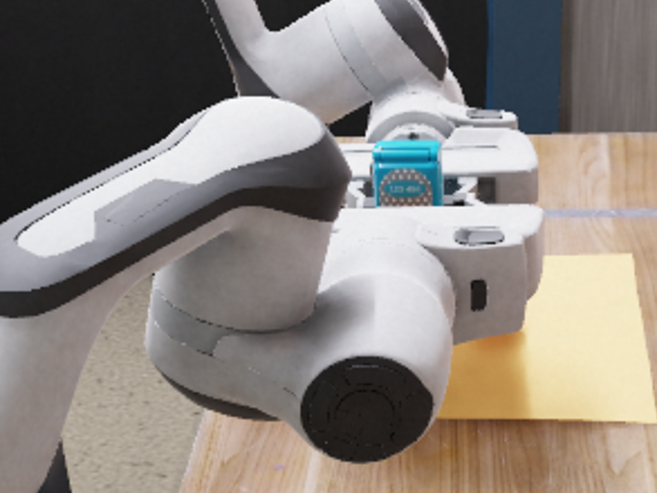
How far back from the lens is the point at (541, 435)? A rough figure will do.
1.2 metres
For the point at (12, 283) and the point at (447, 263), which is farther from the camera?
the point at (447, 263)
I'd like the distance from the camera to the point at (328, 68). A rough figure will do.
1.2 metres
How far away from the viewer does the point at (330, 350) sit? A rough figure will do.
0.7 metres
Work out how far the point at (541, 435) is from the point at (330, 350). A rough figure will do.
0.5 metres
